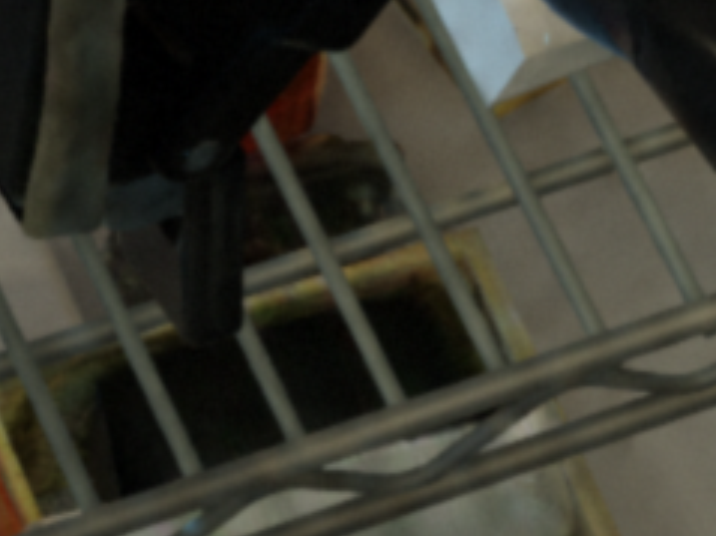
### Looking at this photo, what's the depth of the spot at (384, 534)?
~6.0 ft

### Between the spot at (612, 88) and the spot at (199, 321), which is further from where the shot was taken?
the spot at (612, 88)

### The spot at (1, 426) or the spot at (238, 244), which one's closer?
the spot at (238, 244)

